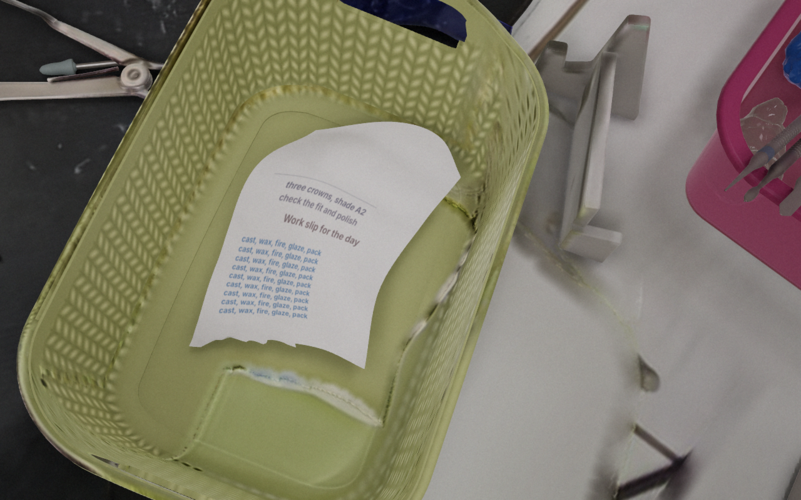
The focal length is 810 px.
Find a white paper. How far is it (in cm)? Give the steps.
Position in the image: (361, 212)
Edges: (272, 339), (381, 121)
Apparent size = √((381 - 272)² + (339 - 121)²) = 244 px
Actual size ≈ 9.1 cm
Distance from the camera = focal length × actual size / apparent size = 810 × 9.1 / 244 = 30.2 cm
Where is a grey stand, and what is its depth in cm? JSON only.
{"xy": [601, 95], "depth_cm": 31.3}
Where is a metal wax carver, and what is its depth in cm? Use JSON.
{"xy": [772, 173], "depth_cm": 27.5}
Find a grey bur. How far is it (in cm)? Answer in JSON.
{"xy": [65, 65], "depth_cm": 33.0}
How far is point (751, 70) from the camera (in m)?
0.29
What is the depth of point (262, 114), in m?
0.33
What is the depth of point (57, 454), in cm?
29.1
